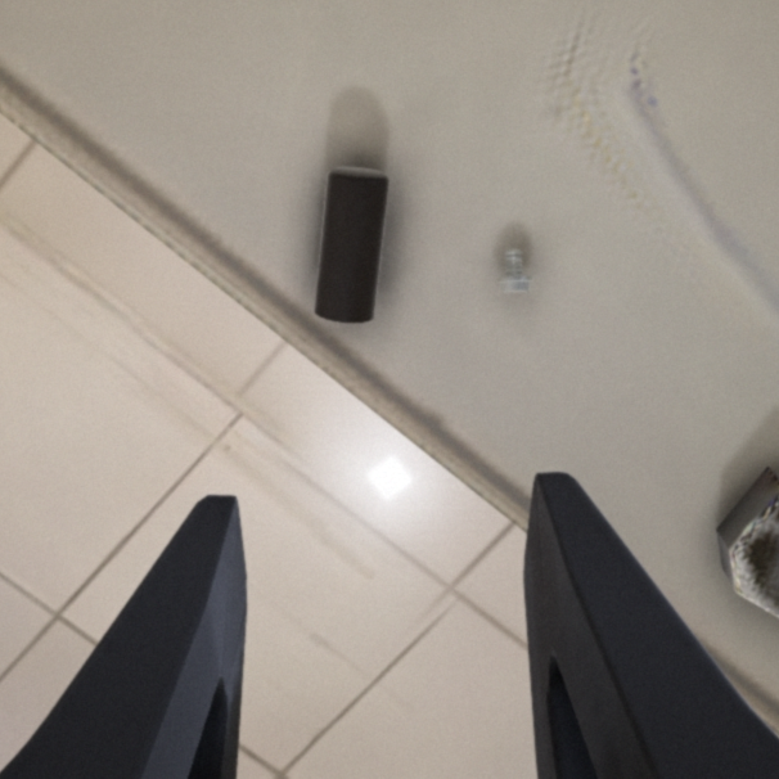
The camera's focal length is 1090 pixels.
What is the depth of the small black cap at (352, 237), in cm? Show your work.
Actual span ≈ 2.4 cm
Edge pixels: (344, 322), (359, 167)
Span in the image = √((359 − 344)² + (322 − 167)²) = 156 px
Distance = focal length × actual span ÷ span in the image = 1090 × 2.4 ÷ 156 = 16.8 cm
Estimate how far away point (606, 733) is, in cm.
6.8
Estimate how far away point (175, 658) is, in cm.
7.2
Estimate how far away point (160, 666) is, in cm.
7.1
